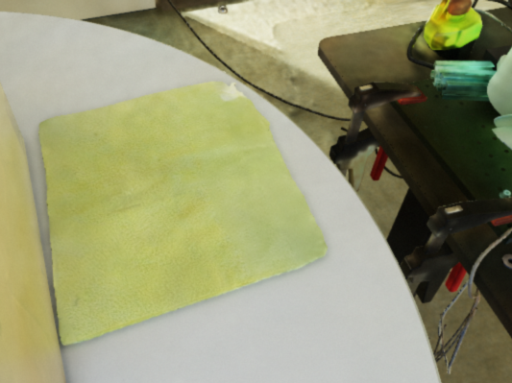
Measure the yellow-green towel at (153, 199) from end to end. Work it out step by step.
Real size ≈ 32.0 cm
Edge pixels: (50, 235), (282, 156)
Apparent size = √((282 - 50)² + (235 - 156)²) = 245 px
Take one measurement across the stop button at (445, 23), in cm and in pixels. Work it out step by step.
Real size ≈ 7.9 cm
Edge pixels: (429, 16), (476, 38)
Apparent size = √((476 - 429)² + (38 - 16)²) = 52 px
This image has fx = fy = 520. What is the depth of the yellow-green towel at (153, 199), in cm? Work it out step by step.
Distance from the camera = focal length · real size / apparent size = 520 · 32.0 / 245 = 67.9 cm
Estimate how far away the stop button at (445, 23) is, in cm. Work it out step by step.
Distance from the camera = focal length · real size / apparent size = 520 · 7.9 / 52 = 79.0 cm
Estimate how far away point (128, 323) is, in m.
0.56
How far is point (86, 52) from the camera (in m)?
0.88
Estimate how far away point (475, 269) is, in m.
0.57
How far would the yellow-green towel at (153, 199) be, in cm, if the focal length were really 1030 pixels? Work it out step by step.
Distance from the camera = focal length · real size / apparent size = 1030 · 32.0 / 245 = 134.5 cm
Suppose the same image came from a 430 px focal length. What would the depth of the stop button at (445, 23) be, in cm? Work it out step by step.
Distance from the camera = focal length · real size / apparent size = 430 · 7.9 / 52 = 65.3 cm
